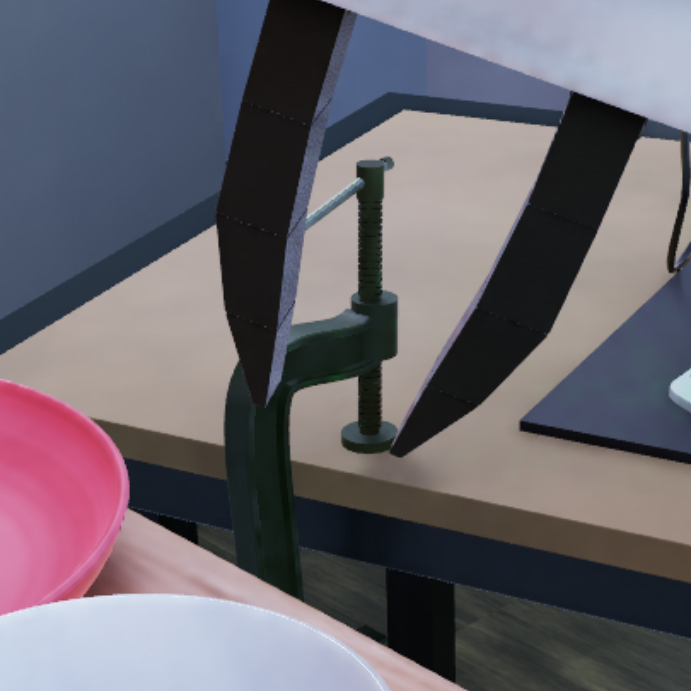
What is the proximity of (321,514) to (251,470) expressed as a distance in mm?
77

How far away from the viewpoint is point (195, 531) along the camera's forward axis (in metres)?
1.238

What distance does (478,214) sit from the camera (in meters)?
1.200

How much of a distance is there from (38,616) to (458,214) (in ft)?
2.781

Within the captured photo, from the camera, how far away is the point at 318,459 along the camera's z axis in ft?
2.983

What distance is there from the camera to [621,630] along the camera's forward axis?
2.238 meters

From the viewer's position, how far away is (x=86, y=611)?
0.374 meters

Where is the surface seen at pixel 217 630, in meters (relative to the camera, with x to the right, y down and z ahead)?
(-0.024, 0.052, 0.373)

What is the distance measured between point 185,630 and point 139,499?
0.613 metres

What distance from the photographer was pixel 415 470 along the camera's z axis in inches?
35.30

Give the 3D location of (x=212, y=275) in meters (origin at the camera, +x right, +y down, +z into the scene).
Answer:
(-0.073, -0.038, 1.124)

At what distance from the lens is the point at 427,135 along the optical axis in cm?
134.3

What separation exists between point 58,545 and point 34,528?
1.5 cm

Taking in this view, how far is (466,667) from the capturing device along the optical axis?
2.176 m

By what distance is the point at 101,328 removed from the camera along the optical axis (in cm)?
105.9

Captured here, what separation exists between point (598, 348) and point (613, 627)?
129.4 cm

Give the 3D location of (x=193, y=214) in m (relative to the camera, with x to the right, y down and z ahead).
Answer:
(-0.095, -0.082, 1.273)
